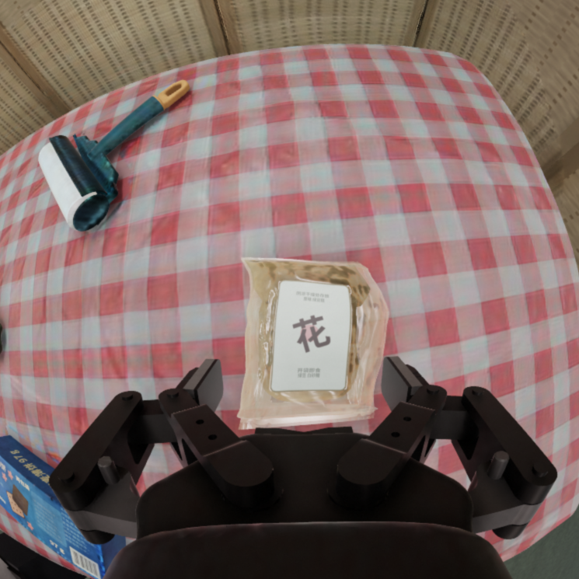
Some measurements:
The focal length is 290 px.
which one closer to camera, the snack packet seen at (338, 314) or the point at (58, 182)?
Answer:
snack packet seen at (338, 314)
Depth to the point at (444, 427), please. Report lengths in centimeters. Just the number.
Answer:
9.2
distance camera the point at (430, 448)
Report lengths in centimeters. Just the number.
Answer:
9.1
Could you estimate how far the point at (563, 167) is from the camera (centimeters)? Just the number.
Answer:
29.8
Along the viewing direction, how far away is the point at (68, 158) (centimeters)? Just the number.
Answer:
24.1
